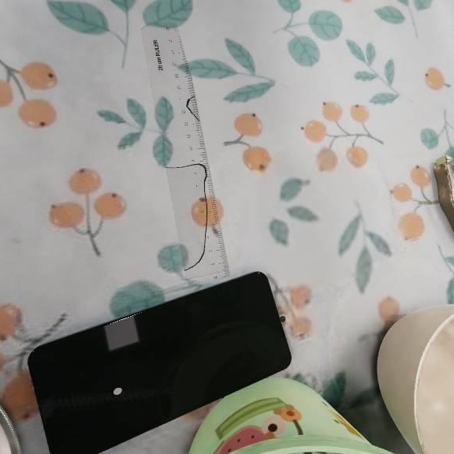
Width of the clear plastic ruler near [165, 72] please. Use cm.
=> I'd put it at 3.3 centimetres.
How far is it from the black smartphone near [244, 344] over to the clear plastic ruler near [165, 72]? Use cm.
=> Looks like 21.4 centimetres.
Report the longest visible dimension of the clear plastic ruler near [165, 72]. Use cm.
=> Around 20.2 centimetres long.
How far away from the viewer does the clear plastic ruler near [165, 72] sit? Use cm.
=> Roughly 18.0 centimetres.
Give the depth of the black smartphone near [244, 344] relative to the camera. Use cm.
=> Close to 16.4 centimetres.
